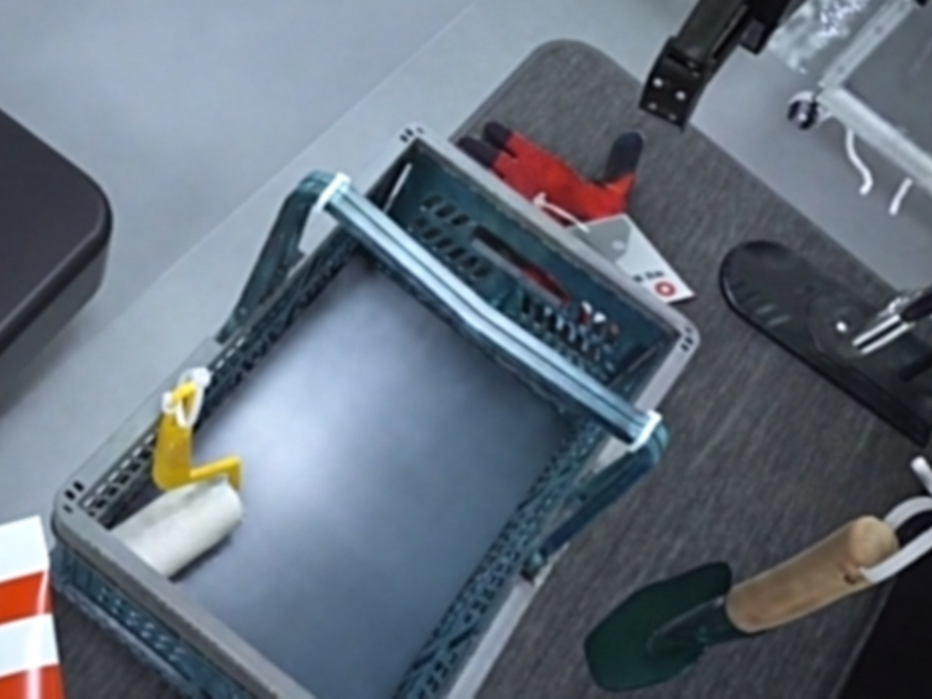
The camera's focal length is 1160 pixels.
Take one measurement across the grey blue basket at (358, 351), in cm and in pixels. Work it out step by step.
Physical span: about 20.2 cm
Edge pixels: (213, 335), (538, 588)
Apparent span = sqrt((538 - 213)^2 + (588 - 335)^2) = 412 px
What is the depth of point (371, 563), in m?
0.684
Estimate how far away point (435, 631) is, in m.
0.668
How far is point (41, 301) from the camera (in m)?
1.225
